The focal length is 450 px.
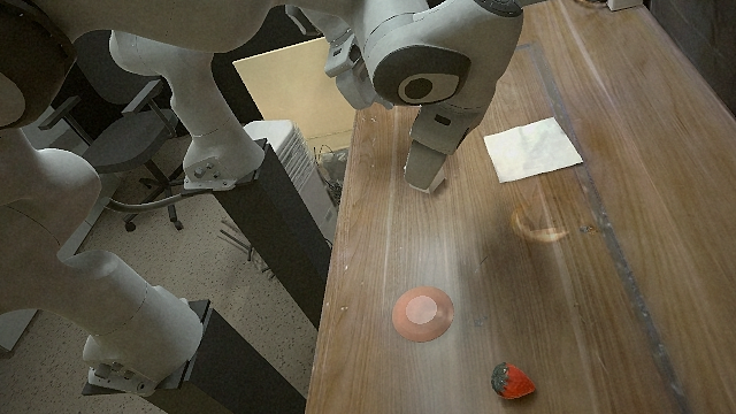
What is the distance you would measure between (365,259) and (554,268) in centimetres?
32.1

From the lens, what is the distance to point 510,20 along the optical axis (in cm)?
47.5

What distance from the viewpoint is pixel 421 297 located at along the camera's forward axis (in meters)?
0.721

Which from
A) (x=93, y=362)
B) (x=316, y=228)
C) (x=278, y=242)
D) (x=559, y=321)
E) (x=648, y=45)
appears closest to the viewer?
(x=559, y=321)

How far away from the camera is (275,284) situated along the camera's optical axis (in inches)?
80.03

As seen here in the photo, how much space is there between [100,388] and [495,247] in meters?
0.731

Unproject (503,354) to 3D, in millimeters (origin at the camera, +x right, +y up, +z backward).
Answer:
(189, -207, -632)

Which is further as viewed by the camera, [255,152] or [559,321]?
[255,152]

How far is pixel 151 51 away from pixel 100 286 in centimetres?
47.9

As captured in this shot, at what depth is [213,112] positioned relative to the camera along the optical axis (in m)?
1.012

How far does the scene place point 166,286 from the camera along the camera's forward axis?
2239mm

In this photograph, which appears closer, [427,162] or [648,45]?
[427,162]

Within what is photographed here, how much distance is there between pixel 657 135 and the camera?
0.818m

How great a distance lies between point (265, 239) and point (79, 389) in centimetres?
136.7

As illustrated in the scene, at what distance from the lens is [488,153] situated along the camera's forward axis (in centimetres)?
91.8

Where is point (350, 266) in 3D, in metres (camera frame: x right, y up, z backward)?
(-0.033, -0.108, -0.824)

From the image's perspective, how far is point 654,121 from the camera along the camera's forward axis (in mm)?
843
